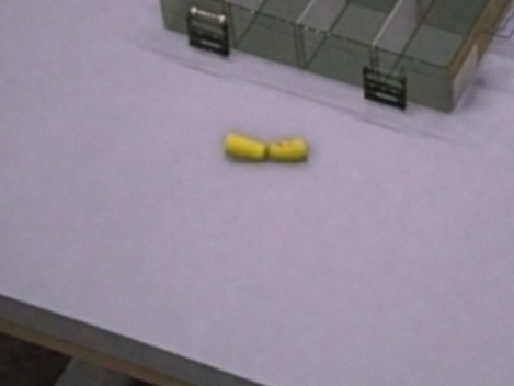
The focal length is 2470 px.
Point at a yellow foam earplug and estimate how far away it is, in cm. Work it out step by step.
Position in the image: (295, 150)
Edge pixels: (268, 153), (305, 147)
Size in pixels = √((305 - 268)² + (153 - 147)²) = 37 px
True size ≈ 2.2 cm
Depth = focal length × true size / size in pixels = 2470 × 2.2 / 37 = 146.9 cm
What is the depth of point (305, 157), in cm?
143.8
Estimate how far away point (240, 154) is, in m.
1.441
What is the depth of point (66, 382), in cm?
210.2
